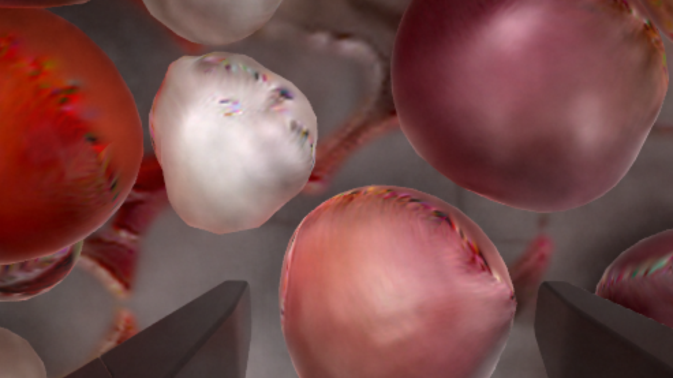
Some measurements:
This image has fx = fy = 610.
Input: The spot at (520, 272) vs the onion at (374, 262): is the first one farther from the camera?
Output: yes
Input: need distance the spot at (135, 315) to the spot at (230, 73)
In mm, please.
Output: 68 millimetres
Input: How far is the spot at (126, 336) from where the picture was taken? In mm, please.
Output: 138 millimetres
Input: Which is nearest the camera out of the spot at (135, 315) and the spot at (230, 73)?
Output: the spot at (230, 73)
Input: From where this photo was taken, how far away is the spot at (355, 160)? In mm, please.
Output: 119 millimetres
Input: Would you say the spot at (560, 344) sits under 200 millimetres away from the camera?
Output: yes
Input: Could you estimate how far the spot at (167, 12) is from the camera? In mm, please.
Output: 88 millimetres
